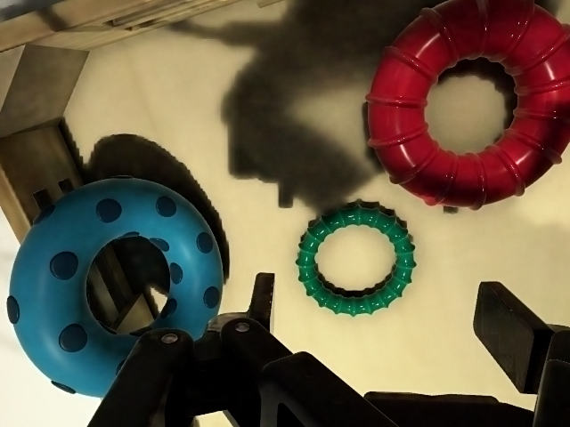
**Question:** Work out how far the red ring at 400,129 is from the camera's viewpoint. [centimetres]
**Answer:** 18.4

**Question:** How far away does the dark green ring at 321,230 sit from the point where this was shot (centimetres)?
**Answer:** 21.7

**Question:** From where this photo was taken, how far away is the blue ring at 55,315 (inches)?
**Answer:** 6.1

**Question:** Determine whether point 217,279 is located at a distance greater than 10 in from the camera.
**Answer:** No.

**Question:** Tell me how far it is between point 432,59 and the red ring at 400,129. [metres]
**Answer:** 0.031

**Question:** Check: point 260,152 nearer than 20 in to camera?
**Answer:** Yes.

